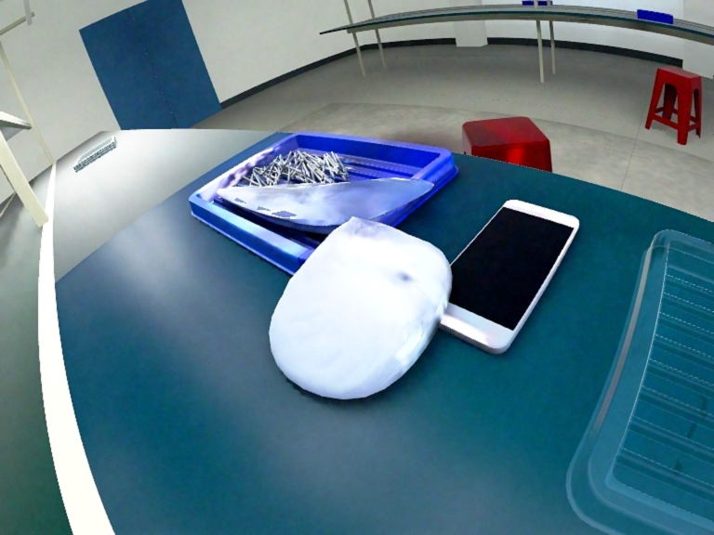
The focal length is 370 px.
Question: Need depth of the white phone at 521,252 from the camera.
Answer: Approx. 10.1 in

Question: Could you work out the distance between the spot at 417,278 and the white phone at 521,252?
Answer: Approx. 3.6 in

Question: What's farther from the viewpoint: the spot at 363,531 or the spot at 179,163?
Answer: The spot at 179,163

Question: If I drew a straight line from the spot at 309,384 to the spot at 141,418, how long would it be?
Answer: Approx. 5.6 in

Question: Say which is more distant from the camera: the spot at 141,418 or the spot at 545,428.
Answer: The spot at 141,418

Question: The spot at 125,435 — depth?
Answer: Approx. 8.6 in

